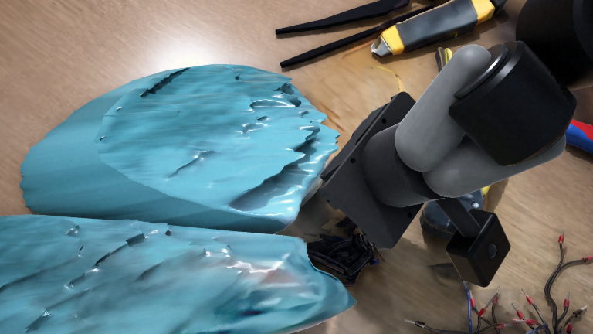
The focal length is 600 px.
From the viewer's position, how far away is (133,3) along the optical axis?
2.118 feet

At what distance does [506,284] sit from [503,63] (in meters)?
0.243

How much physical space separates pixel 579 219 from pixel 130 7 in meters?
0.490

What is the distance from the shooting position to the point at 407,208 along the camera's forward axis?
430 mm

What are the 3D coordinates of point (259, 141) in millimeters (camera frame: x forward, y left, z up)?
(466, 28, 20)

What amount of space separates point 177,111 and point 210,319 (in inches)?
7.50

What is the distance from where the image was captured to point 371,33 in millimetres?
620

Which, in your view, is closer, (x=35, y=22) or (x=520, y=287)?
(x=520, y=287)

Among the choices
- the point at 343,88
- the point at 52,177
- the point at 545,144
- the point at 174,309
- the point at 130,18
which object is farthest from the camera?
the point at 130,18

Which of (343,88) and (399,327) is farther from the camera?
(343,88)

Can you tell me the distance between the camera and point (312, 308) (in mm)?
404

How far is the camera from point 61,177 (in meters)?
0.518

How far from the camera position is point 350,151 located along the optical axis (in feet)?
1.442

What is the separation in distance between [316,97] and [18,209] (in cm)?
29.2

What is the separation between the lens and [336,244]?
0.512 m

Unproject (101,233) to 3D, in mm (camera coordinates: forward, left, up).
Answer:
(458, 148, -51)

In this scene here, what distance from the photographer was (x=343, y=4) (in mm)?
646

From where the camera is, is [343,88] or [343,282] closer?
[343,282]

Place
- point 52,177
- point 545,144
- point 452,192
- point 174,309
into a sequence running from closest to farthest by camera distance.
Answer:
point 545,144, point 452,192, point 174,309, point 52,177

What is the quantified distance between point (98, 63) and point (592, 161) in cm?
48.7

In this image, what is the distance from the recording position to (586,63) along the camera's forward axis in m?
0.314

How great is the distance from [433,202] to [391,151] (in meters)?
0.142

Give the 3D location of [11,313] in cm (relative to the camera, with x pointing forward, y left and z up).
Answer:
(42.9, 20.2, -10.4)
